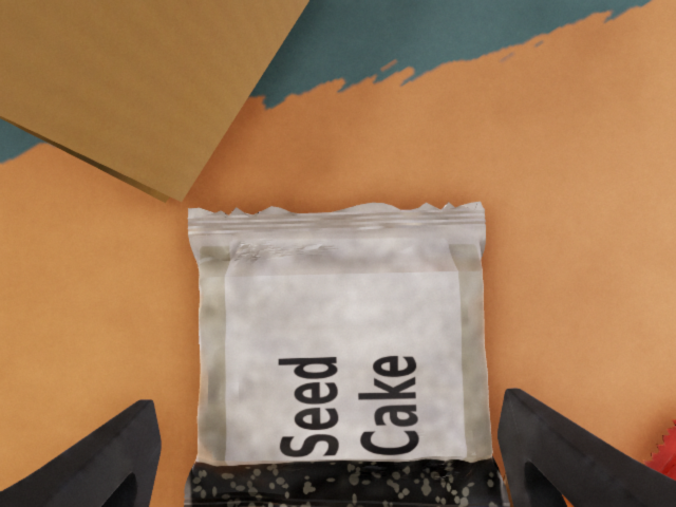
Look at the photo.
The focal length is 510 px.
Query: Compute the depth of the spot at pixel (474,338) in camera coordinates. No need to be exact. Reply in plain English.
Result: 0.12 m.
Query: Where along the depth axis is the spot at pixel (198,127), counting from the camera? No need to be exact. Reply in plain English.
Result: Estimated at 0.10 m.
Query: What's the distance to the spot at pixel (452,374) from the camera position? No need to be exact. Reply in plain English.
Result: That's 0.12 m.
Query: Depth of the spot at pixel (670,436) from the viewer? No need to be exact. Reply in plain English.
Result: Close to 0.13 m.
